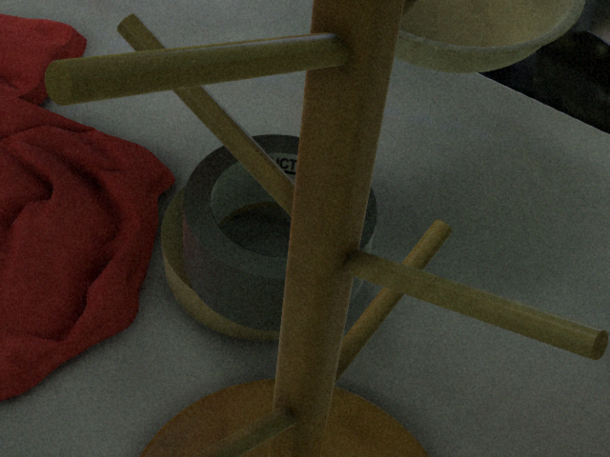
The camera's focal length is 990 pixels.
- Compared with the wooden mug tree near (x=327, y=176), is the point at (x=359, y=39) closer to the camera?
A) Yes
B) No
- A) Yes
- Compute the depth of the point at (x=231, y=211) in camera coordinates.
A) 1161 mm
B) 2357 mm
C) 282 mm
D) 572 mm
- D) 572 mm
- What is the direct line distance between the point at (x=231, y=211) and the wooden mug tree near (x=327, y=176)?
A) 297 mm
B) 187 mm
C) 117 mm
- A) 297 mm
